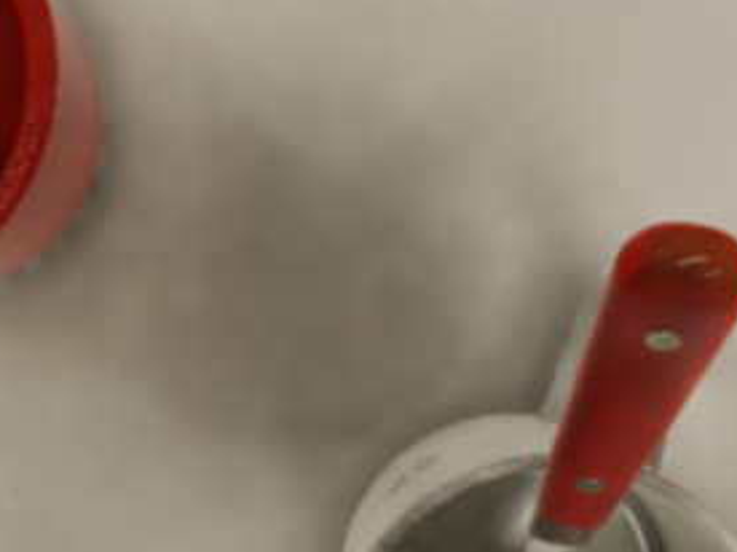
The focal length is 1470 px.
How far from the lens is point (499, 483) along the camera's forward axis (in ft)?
1.135

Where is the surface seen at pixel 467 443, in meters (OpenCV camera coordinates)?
(0.020, 0.034, 0.300)

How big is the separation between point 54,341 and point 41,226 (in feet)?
0.130

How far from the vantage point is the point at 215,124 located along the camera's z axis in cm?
35.6

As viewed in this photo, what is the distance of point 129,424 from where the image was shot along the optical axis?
0.355 meters

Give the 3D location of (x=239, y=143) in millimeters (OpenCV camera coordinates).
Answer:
(-31, -31, 356)

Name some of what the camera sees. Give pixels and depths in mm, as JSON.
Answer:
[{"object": "red handled utensil", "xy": [615, 403], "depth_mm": 217}]

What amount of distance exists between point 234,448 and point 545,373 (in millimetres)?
77

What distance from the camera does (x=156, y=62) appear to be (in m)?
0.357

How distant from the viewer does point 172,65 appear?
1.170 ft

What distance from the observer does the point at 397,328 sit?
0.355 m

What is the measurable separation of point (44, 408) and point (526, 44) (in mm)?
145

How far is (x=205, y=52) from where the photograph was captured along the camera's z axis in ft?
1.170

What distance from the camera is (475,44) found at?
0.357 meters
